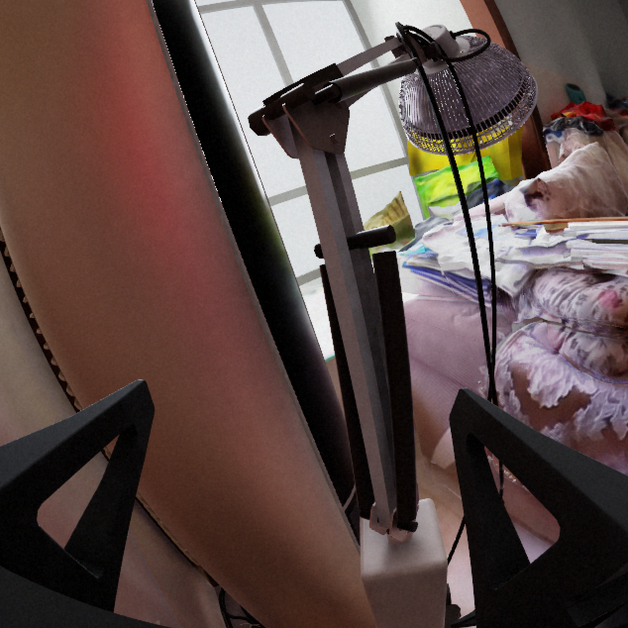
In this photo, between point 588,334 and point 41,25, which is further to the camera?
point 588,334

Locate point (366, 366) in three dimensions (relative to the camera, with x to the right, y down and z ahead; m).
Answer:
(0.026, 0.025, 0.174)

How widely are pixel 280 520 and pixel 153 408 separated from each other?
15.36 inches

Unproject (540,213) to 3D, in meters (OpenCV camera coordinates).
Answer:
(0.542, -0.235, 0.719)

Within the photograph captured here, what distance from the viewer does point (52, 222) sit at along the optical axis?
272 mm

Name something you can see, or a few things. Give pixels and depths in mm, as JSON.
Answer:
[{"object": "cream booklet", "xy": [592, 226], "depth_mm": 535}, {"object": "pale lavender book", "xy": [627, 235], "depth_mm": 449}, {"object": "black power cord", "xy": [437, 117], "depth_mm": 261}]

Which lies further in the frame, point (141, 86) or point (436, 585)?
point (141, 86)

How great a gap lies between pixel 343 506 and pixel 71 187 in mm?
532

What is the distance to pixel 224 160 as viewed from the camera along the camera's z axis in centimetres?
35.1

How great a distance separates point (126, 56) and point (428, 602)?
0.539 metres

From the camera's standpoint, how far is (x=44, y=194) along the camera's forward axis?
263mm

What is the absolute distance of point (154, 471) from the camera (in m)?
0.370

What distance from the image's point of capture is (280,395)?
15.94 inches

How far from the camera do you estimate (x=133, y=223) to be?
11.59 inches

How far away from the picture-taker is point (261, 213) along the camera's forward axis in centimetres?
40.3

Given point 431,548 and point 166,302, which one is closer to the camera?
point 431,548

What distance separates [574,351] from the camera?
48.4 centimetres

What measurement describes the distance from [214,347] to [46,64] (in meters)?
0.348
